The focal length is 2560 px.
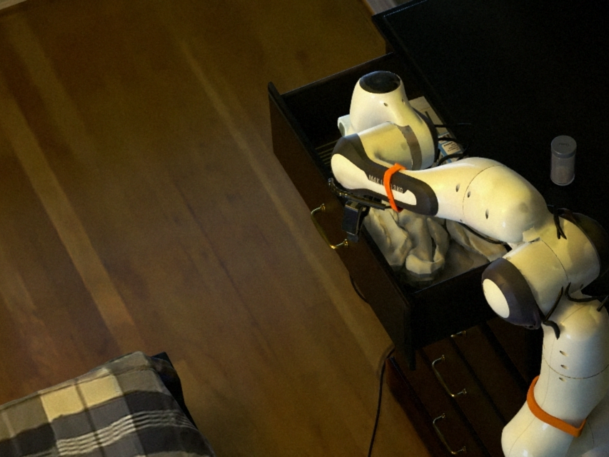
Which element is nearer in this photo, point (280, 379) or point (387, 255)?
point (387, 255)

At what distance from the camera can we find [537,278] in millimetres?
3919

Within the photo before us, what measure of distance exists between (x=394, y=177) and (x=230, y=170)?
2.126 metres

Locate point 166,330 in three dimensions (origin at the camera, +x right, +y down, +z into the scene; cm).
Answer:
(-31.8, 23.5, 589.7)

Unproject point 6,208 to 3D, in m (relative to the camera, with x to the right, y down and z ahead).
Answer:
(-0.716, -0.047, 6.151)

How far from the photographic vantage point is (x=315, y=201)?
4.779m

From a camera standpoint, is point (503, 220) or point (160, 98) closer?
point (503, 220)

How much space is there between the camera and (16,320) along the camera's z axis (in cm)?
593.6

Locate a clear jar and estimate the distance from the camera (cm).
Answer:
(558, 168), 452.7 cm

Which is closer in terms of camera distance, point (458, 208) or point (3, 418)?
point (458, 208)

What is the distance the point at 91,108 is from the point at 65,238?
41.7cm

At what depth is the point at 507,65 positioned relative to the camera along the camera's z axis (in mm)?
4758

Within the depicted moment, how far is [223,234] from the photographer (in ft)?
19.908

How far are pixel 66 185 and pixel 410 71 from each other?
1.631m

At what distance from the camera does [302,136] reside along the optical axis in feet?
15.476

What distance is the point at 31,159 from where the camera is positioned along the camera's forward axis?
6247 mm

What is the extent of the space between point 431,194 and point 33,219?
7.372 ft

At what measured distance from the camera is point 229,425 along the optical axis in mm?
5720
